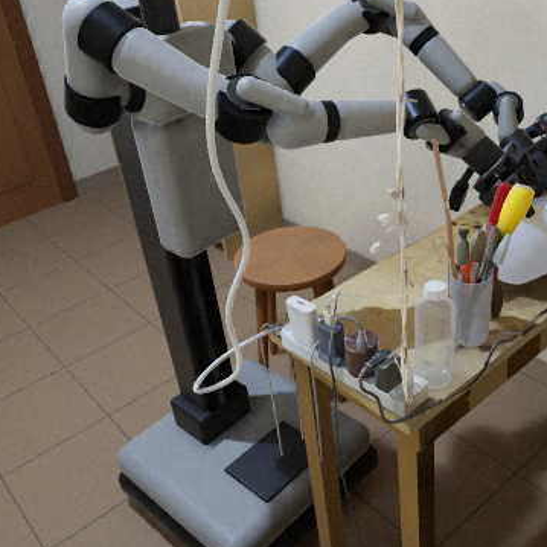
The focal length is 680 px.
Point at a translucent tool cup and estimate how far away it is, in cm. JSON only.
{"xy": [479, 316], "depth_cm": 100.5}
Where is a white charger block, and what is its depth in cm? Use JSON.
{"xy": [296, 305], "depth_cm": 100.3}
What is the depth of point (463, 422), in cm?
189.5
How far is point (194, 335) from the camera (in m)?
1.522
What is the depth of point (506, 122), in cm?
126.0
